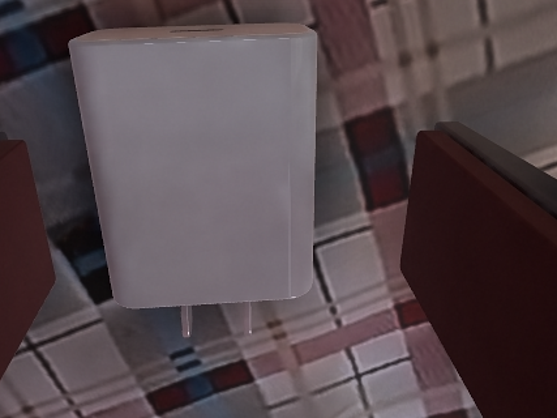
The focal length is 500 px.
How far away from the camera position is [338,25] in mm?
93

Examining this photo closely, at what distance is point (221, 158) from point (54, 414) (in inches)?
3.40

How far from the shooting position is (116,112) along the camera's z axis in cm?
7.4

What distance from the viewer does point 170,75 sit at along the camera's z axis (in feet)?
0.24

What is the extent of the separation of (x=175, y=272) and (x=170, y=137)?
0.02m

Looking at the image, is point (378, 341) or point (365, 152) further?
point (378, 341)

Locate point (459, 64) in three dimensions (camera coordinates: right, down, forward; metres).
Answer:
(0.035, -0.028, 0.098)

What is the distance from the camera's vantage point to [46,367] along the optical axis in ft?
0.38

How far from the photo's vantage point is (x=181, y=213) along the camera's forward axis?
0.08m

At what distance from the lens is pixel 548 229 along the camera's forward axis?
44 millimetres

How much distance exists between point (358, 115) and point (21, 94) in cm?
6.5

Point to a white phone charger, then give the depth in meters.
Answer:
(178,118), 0.075 meters

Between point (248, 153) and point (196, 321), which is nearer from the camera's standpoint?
point (248, 153)

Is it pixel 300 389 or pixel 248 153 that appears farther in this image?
pixel 300 389

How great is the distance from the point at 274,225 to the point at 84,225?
45 mm

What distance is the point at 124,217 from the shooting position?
0.265ft

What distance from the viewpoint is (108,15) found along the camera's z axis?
0.09 metres

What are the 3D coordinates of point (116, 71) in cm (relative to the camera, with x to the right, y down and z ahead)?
(-2.3, -2.0, 7.1)
